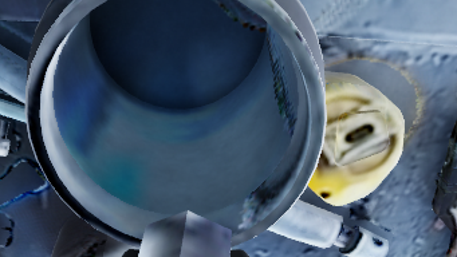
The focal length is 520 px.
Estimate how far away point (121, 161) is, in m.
0.176
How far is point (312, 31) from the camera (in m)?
0.134
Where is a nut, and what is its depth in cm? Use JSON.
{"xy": [185, 248], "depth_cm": 7.7}
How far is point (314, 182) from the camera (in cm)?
21.9
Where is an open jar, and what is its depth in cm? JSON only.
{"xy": [176, 111], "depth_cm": 23.5}
